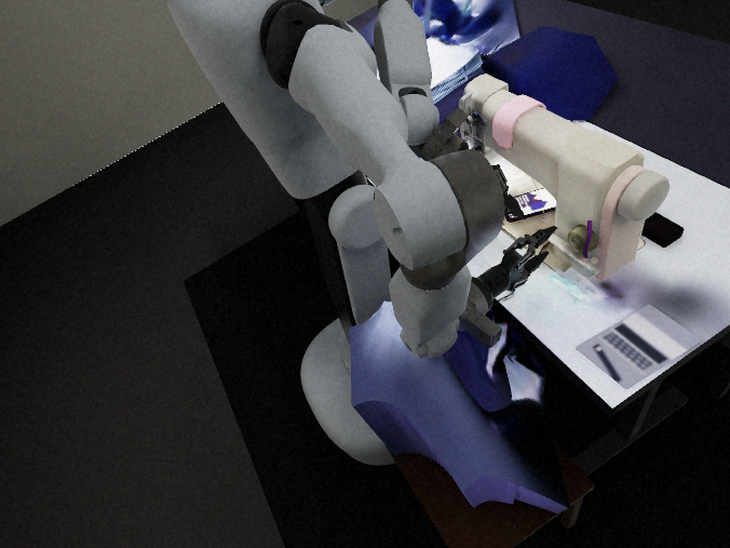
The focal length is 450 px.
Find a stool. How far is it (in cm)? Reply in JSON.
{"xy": [451, 511], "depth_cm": 106.6}
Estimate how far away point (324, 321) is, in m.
2.06
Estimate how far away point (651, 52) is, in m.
1.30
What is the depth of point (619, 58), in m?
1.33
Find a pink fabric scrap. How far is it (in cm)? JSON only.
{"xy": [507, 112], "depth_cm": 89.6}
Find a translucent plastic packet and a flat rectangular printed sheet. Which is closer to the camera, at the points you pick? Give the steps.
Translucent plastic packet: pixel (577, 282), depth ≈ 93.5 cm
Flat rectangular printed sheet: pixel (636, 355), depth ≈ 81.6 cm
Compare the depths: 81.6 < 93.5
Closer: flat rectangular printed sheet
